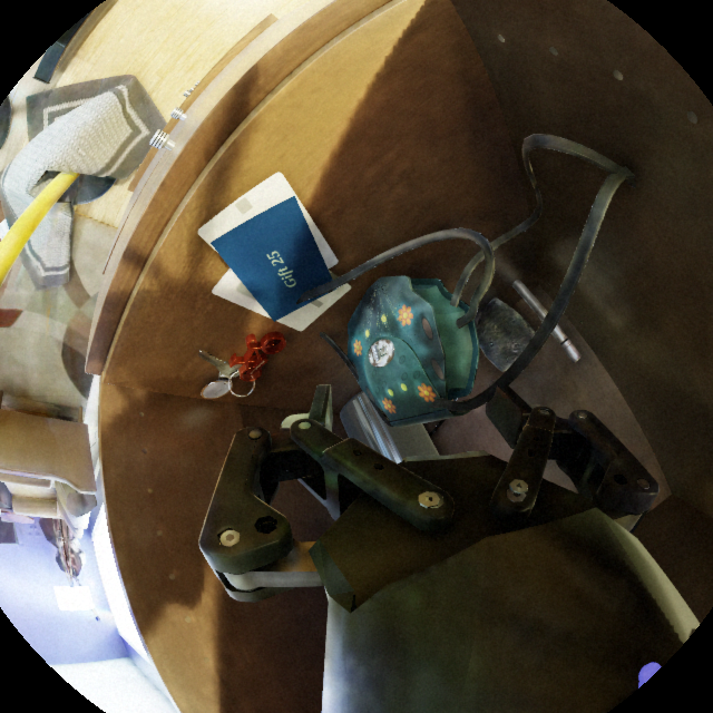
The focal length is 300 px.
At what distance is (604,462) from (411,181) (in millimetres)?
178

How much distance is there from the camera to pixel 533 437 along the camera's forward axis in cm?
8.6

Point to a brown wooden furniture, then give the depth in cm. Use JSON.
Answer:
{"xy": [212, 120], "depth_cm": 9.8}

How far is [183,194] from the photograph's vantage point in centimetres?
12.2

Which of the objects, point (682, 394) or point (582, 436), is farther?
point (682, 394)

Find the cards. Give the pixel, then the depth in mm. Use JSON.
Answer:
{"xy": [285, 244], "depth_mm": 162}

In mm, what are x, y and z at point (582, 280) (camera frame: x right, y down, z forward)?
(208, -70, 216)

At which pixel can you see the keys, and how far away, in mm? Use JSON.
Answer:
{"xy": [254, 365], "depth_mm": 238}

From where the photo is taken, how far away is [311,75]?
90 millimetres

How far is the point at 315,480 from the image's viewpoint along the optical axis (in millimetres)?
111

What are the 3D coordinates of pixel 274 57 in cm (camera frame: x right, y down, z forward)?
(-3.7, -13.4, 8.3)

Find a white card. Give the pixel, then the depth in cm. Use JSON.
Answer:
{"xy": [273, 193], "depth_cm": 13.3}

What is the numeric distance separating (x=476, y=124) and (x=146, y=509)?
1.093 feet

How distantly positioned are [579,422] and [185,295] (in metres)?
0.219

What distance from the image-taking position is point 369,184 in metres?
0.154

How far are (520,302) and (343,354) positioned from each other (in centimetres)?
27.7

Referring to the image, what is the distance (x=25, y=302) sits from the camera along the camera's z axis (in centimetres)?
80.2

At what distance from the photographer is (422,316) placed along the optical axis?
0.590ft

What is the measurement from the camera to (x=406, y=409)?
0.707ft

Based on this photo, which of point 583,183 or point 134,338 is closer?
point 583,183
